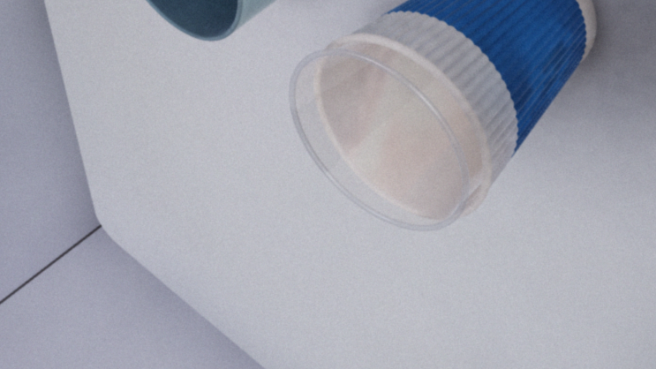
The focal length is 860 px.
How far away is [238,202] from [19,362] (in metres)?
0.32

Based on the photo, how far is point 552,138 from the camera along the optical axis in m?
0.38

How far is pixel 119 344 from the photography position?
820 mm

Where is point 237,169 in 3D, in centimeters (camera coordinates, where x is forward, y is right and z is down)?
(60.3, -6.4, -1.1)

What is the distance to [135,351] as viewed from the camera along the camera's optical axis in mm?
817

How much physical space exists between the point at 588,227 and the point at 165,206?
1.399ft

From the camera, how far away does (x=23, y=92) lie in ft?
2.27

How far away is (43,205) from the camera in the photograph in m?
0.80

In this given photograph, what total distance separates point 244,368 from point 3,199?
26.7cm

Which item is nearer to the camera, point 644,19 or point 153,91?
point 644,19

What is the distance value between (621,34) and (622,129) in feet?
0.15

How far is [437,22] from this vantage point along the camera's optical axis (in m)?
0.28

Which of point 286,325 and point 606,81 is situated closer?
point 606,81

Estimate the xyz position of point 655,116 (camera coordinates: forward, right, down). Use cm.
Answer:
(33.4, 12.8, -2.6)

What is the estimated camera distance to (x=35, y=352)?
80.9cm

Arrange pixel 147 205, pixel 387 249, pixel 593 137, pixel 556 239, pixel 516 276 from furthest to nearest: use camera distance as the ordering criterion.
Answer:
pixel 147 205
pixel 387 249
pixel 516 276
pixel 556 239
pixel 593 137

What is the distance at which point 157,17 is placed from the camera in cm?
54.9
